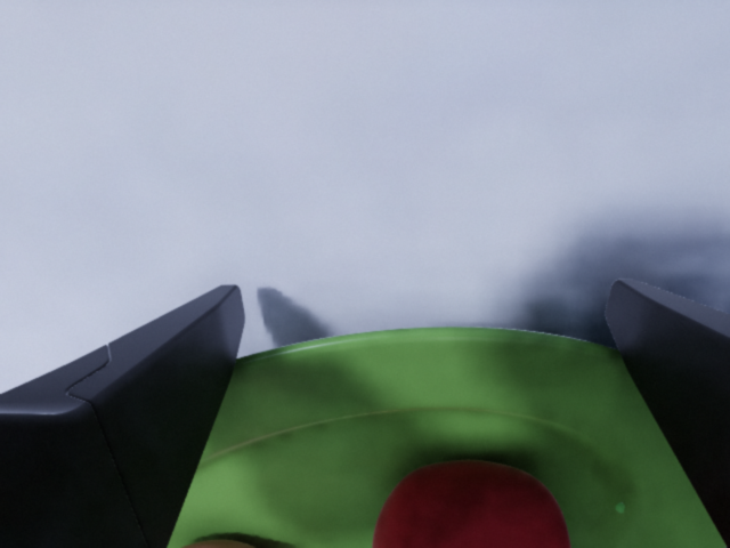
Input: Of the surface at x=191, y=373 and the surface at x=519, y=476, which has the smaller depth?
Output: the surface at x=191, y=373
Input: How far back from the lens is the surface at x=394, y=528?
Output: 0.116 metres
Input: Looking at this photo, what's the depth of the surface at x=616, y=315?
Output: 0.105 metres
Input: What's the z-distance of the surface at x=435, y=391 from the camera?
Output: 0.112 metres
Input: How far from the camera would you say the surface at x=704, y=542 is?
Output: 0.135 metres
